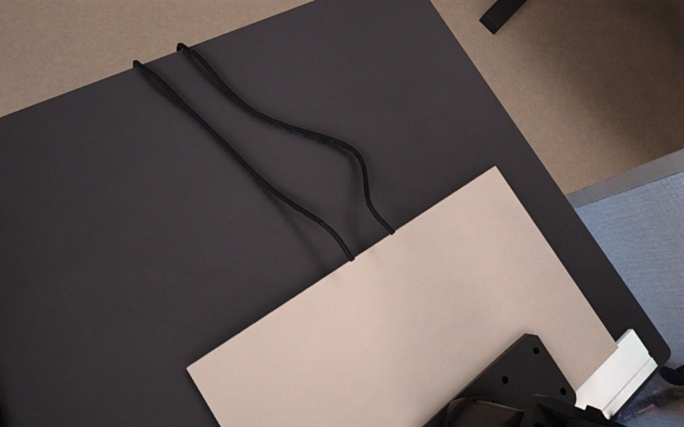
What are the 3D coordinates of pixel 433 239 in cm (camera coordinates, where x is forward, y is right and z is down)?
(38.1, 8.0, 2.2)

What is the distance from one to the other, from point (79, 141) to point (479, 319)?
352mm

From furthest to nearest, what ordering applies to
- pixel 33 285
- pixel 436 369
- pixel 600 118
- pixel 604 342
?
pixel 600 118
pixel 604 342
pixel 436 369
pixel 33 285

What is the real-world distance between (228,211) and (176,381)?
130mm

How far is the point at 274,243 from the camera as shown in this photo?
1.159 ft

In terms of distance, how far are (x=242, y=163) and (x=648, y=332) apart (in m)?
0.42

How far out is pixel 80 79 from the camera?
1.05 m

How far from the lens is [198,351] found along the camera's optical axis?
318 millimetres

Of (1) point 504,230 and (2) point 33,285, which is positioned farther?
(1) point 504,230

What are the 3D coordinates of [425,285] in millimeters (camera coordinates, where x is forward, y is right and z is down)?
(368, 71, 61)

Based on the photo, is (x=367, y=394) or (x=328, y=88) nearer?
(x=367, y=394)

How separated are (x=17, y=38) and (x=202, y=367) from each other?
1.12 metres

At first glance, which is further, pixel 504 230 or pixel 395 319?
pixel 504 230

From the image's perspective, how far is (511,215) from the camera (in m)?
0.41

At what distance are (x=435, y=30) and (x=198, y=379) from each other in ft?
1.29

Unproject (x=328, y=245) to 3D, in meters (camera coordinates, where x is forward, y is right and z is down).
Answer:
(0.365, -0.011, 0.027)

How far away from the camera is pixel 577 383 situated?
0.38m

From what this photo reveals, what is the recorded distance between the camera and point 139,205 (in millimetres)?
333

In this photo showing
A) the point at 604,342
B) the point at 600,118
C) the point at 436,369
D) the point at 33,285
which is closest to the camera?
the point at 33,285

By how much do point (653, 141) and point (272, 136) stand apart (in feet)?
5.32

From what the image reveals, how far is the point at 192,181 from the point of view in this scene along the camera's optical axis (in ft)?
1.14

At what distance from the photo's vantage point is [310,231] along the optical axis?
1.193 feet

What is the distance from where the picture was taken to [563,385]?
1.215 ft
